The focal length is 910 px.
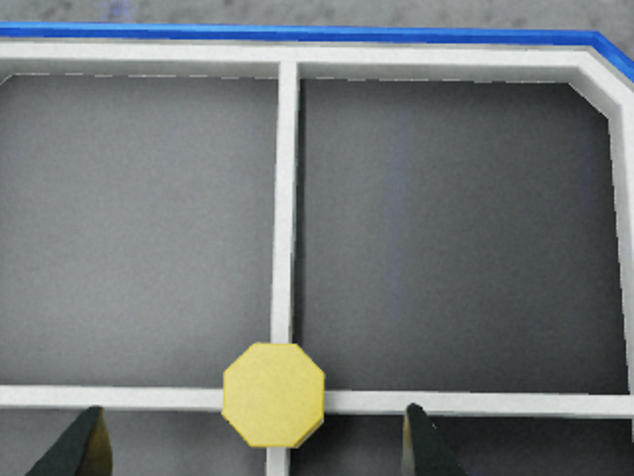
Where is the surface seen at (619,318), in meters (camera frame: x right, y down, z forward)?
(0.046, 0.012, 0.140)

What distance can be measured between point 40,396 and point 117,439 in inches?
0.52

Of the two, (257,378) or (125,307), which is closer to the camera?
(257,378)

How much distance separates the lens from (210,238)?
0.470 ft

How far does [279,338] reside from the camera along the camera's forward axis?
0.134 meters

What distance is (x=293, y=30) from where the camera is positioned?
0.143m

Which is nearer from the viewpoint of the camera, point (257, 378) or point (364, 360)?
point (257, 378)

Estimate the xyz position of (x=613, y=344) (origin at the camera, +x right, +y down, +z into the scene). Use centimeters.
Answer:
(4.5, 1.6, 13.9)

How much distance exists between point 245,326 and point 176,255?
0.016 metres

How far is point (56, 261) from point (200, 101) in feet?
0.112

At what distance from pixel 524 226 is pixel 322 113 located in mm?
37

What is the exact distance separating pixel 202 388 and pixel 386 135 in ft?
0.161

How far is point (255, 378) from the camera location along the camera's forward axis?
0.118 m

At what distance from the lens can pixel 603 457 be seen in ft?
0.444

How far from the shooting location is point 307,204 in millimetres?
144

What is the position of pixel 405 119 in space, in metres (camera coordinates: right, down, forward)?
(0.015, -0.019, 0.147)

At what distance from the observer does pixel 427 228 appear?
14.3cm

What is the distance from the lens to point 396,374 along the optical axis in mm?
138

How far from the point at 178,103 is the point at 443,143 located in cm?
4.4

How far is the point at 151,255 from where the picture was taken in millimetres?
143
